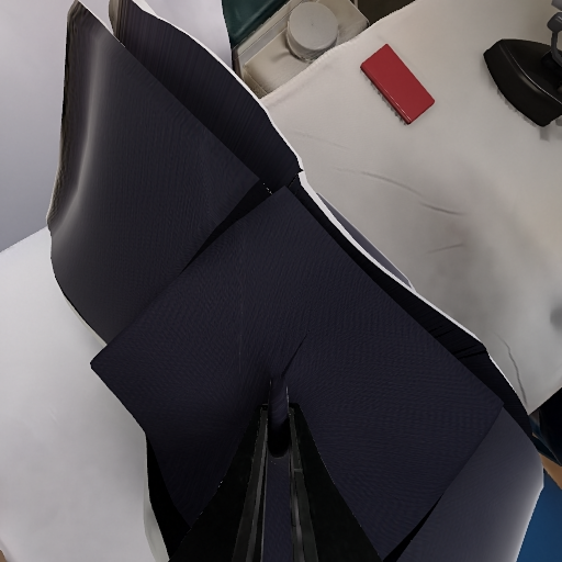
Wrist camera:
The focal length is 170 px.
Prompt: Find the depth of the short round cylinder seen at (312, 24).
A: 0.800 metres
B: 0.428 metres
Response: B

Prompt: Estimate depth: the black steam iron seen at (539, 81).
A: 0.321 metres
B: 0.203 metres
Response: A

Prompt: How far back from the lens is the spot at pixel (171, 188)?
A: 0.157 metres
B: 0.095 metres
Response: B

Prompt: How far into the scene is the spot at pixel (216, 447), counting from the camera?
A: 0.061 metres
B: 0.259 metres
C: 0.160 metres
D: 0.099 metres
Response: D

